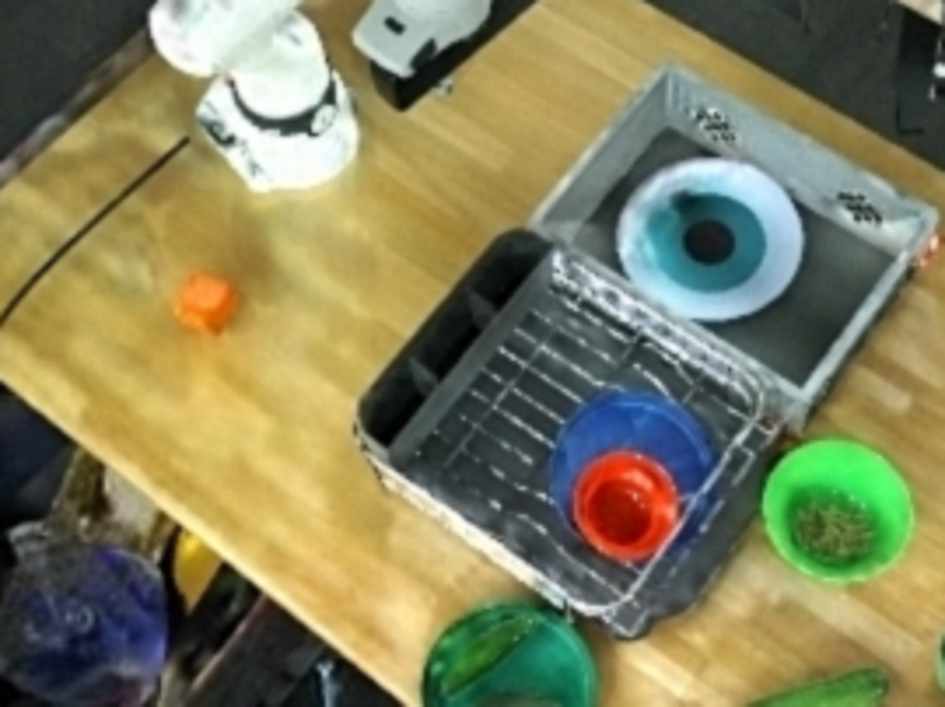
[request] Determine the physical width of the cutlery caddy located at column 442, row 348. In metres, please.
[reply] 0.09 metres
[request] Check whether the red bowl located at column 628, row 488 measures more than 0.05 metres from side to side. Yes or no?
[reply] yes
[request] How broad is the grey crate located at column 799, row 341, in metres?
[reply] 0.40 metres
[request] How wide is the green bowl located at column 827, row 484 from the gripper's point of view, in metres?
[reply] 0.16 metres
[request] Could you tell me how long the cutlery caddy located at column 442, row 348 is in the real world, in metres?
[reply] 0.32 metres
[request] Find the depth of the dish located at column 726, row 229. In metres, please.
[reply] 1.94 metres
